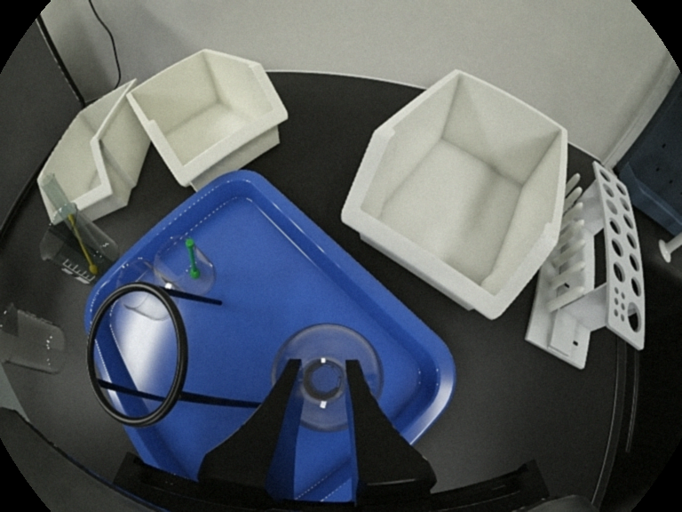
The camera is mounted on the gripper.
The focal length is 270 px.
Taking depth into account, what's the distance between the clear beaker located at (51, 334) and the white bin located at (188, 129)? 0.391 metres.
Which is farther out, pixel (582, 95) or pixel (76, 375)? Pixel (582, 95).
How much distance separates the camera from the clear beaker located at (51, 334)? 0.184 metres.
